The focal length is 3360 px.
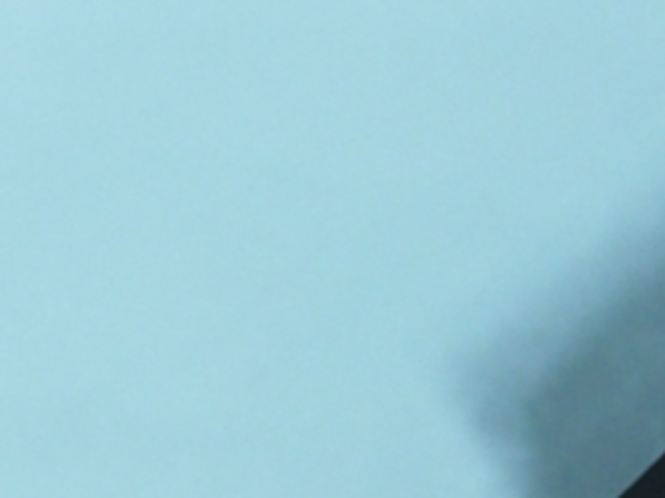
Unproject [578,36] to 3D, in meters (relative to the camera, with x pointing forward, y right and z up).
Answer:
(0.889, 0.065, 0.056)

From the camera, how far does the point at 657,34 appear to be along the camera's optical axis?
0.90m

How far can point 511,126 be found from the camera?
89.0 centimetres

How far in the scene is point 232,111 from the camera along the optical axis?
0.84m

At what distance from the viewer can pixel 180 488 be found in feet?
2.90

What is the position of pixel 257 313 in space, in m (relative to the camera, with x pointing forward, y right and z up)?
(0.871, -0.019, -0.017)

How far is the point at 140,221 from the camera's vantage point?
83.6 centimetres

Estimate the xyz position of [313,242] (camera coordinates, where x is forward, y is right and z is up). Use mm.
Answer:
(871, -5, 2)

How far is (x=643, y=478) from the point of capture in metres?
0.82

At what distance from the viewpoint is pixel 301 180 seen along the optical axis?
2.817 ft

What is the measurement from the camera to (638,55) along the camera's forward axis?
904 mm

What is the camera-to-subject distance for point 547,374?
942mm
